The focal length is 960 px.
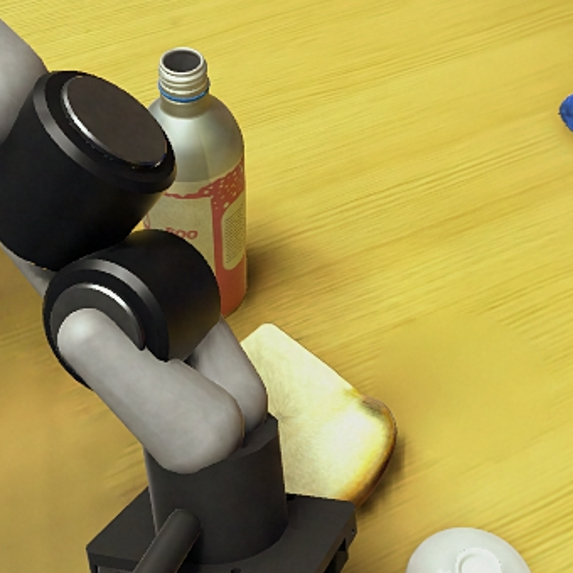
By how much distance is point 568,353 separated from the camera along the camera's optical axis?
2.124 feet

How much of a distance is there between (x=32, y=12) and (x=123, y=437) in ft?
1.52

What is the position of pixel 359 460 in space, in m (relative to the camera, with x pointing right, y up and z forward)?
(0.042, -0.100, 0.550)

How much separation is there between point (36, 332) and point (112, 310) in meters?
0.30

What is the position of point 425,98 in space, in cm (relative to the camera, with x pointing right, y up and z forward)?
(11.8, 16.0, 81.7)

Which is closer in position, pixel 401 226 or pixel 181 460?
pixel 181 460

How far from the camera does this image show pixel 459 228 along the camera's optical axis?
720 mm

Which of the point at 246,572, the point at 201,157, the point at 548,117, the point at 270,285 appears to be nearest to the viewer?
the point at 246,572

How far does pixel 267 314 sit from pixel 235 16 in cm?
35.0

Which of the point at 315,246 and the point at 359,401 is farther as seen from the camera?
the point at 315,246

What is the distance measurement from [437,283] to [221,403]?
0.34 metres

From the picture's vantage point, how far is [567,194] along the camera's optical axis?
745 millimetres

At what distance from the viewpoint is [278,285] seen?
2.234 ft

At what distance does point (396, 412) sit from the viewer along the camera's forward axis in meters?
0.61

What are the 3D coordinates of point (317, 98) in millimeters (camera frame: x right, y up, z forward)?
(26, 159, 814)

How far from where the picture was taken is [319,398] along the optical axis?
22.78 inches

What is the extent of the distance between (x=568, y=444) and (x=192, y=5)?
533 millimetres

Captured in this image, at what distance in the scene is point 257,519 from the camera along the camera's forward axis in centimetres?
39.1

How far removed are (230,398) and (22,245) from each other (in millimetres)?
100

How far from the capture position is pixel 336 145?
0.78 metres

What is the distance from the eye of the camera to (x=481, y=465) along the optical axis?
1.939 ft

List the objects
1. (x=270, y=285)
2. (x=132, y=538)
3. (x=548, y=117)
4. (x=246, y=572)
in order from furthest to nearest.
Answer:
(x=548, y=117)
(x=270, y=285)
(x=132, y=538)
(x=246, y=572)

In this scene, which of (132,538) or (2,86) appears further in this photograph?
(132,538)
